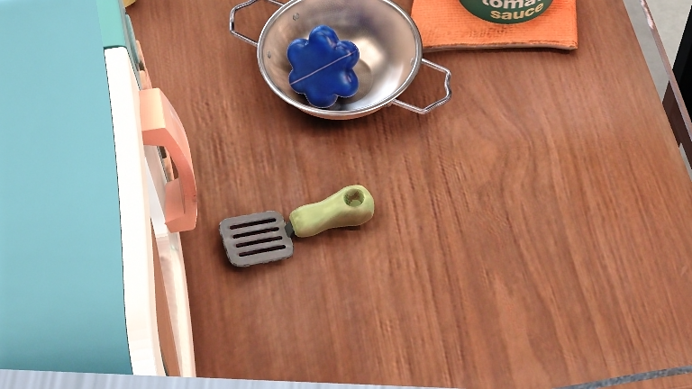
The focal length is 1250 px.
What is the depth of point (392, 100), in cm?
72.4
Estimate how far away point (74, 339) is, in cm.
51.6
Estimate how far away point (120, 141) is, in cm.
56.4
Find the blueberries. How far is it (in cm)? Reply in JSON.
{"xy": [314, 64], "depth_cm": 73.9}
